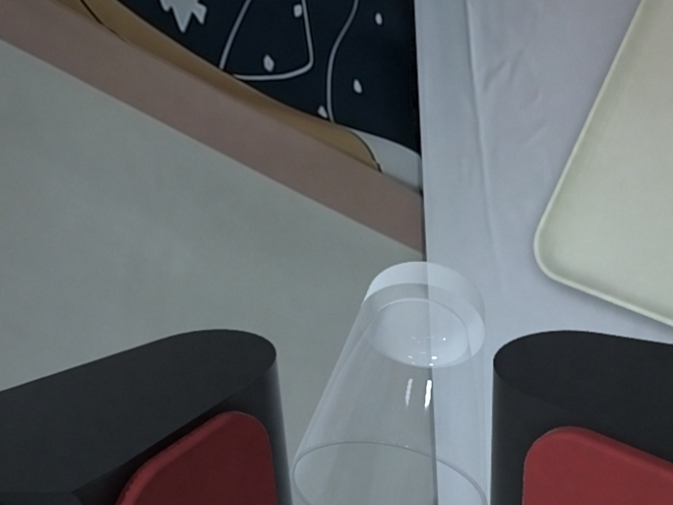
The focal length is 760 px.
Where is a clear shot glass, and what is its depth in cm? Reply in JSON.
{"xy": [374, 436], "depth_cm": 11.3}
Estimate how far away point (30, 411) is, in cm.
10.9
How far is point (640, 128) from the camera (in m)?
0.507
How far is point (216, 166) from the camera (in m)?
0.459
